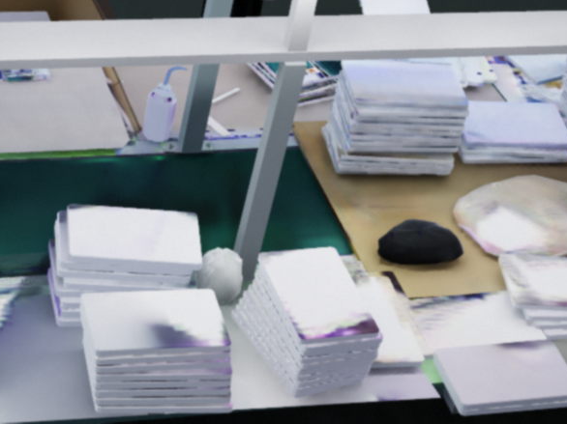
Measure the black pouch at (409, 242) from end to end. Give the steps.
Physical size ≈ 17.1 cm
Opposite edges: (378, 242), (461, 242)
Apparent size = 461 - 378 = 83 px
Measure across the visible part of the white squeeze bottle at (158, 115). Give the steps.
Physical size ≈ 6.1 cm
Opposite edges: (145, 113), (174, 118)
Apparent size = √((174 - 145)² + (118 - 113)²) = 29 px
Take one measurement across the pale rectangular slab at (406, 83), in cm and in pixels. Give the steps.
Physical size ≈ 24.7 cm
Opposite edges: (347, 81), (461, 86)
Apparent size = √((461 - 347)² + (86 - 81)²) = 114 px
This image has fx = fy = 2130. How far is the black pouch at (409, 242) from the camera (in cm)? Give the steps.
Distance from the camera = focal length · physical size / apparent size = 2130 · 17.1 / 83 = 438.8 cm
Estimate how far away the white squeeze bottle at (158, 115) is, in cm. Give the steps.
Distance from the camera = focal length · physical size / apparent size = 2130 · 6.1 / 29 = 448.0 cm
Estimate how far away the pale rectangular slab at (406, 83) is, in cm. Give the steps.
Distance from the camera = focal length · physical size / apparent size = 2130 · 24.7 / 114 = 461.5 cm
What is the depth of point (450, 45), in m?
3.955
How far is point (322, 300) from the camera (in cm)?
387.9
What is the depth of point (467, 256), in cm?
426.7
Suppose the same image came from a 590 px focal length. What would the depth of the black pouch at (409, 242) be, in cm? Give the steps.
Distance from the camera = focal length · physical size / apparent size = 590 · 17.1 / 83 = 121.6 cm
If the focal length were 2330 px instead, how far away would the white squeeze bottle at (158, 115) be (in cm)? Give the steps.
Distance from the camera = focal length · physical size / apparent size = 2330 · 6.1 / 29 = 490.1 cm
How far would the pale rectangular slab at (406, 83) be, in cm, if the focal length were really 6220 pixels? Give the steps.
Distance from the camera = focal length · physical size / apparent size = 6220 · 24.7 / 114 = 1347.7 cm
